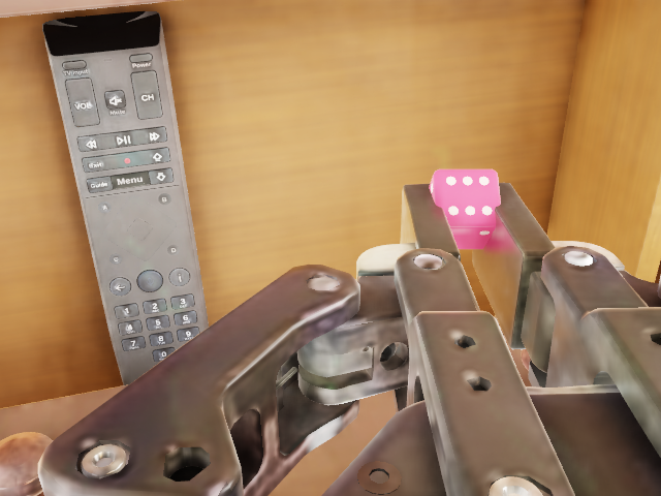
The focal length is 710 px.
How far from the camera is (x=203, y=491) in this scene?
76 mm

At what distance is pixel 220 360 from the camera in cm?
9.7

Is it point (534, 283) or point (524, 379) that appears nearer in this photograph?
point (534, 283)

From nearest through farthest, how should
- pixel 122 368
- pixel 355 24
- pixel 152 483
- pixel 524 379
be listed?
1. pixel 152 483
2. pixel 524 379
3. pixel 355 24
4. pixel 122 368

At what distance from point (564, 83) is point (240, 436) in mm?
301

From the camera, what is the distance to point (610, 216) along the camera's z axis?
1.123 ft

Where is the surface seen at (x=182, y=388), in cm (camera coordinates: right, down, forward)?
(-1.9, 1.8, 9.2)

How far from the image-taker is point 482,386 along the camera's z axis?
8.7cm

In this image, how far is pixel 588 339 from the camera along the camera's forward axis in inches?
4.08

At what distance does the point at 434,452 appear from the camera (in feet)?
0.280

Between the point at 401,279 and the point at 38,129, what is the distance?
0.773 feet

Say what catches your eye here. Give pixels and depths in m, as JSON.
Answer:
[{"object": "remote", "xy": [126, 179], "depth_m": 0.301}]

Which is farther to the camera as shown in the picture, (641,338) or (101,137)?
(101,137)

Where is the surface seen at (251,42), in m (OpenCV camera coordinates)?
(-0.034, -0.088, 0.305)

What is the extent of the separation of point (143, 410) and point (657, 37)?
0.277 m

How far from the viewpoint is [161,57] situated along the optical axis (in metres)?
0.283

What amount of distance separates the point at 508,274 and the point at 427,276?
1.18 inches

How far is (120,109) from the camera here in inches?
11.29
